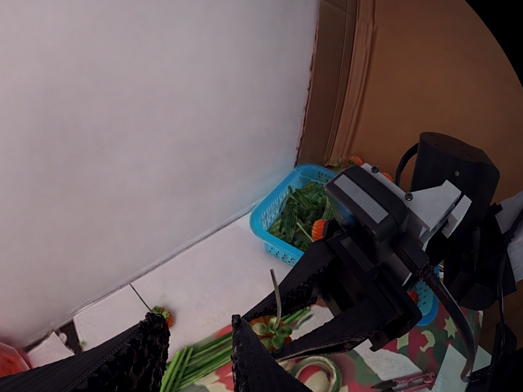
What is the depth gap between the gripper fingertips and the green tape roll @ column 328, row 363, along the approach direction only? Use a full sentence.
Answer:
For the fingertips to be even with the green tape roll @ column 328, row 363, the arm must advance 7.9 cm.
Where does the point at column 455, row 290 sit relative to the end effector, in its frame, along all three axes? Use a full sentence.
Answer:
From the current fingertip position, the point at column 455, row 290 is reached by moving 20.4 cm to the right, 2.8 cm down and 2.8 cm forward.
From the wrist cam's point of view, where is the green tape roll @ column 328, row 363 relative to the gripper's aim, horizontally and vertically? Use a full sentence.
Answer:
To center the green tape roll @ column 328, row 363 on the tool axis, the gripper moves 12.1 cm to the right and 14.6 cm down.
